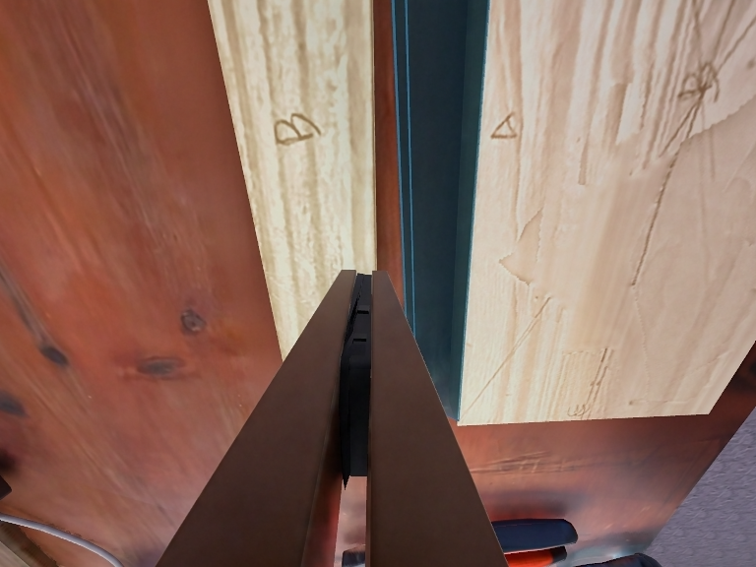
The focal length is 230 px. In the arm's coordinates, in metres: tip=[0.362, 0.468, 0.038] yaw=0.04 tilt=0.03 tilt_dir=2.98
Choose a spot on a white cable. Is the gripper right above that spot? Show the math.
White cable: pixel (95, 549)
Going straight down, the gripper lands at: (368, 276)
Gap right in the picture ≈ -0.261 m
Gap up in the picture ≈ -0.307 m
Picture right, in the arm's axes = (cos(yaw), sin(yaw)) = (cos(0.04), sin(0.04)) = (0.999, 0.040)
Picture up, in the arm's axes = (-sin(yaw), cos(yaw)) = (-0.040, 0.999)
Move = gap right × picture right + gap up × picture up = -0.261 × (0.999, 0.040) + (-0.307) × (-0.040, 0.999) = (-0.248, -0.317) m
Goal = tip + move = (0.362, 0.468) + (-0.248, -0.317) = (0.114, 0.151) m
Length of the move = √((-0.248)² + (-0.317)²) = 0.402 m
Lined up (within 0.02 m)? 0.402 ≥ 0.02, so no
